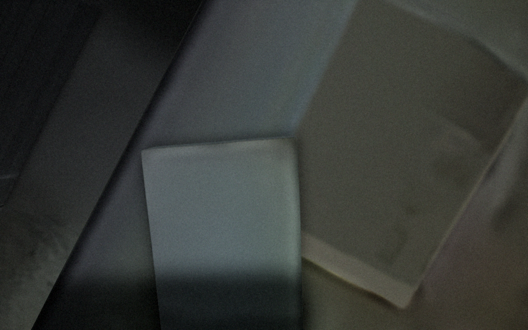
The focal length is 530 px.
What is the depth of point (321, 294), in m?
0.193
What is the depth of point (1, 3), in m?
0.761
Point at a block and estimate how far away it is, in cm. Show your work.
Location: (212, 266)
Opposite edges: (150, 238), (300, 232)
Size in the image = sqrt((300 - 150)**2 + (238 - 232)**2) = 150 px
Physical size ~ 5.0 cm
Depth = focal length * physical size / size in the image = 530 * 5.0 / 150 = 17.7 cm
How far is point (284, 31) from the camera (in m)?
0.184
